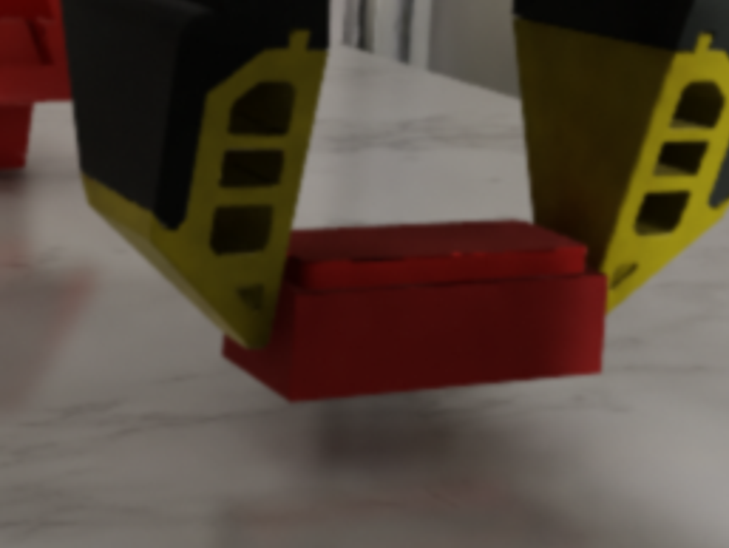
Query: Pick the farther one: pixel column 208, row 359 or pixel column 80, row 237. Return JSON.
Result: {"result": "pixel column 80, row 237"}
Query: How far is pixel column 588, row 160 from where the picture was taken? Answer in centimetres. Return JSON.
Result: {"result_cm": 38.6}
Query: I need to know which of pixel column 537, row 211 and pixel column 608, row 532 is farther from the camera. Return JSON.
Result: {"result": "pixel column 537, row 211"}
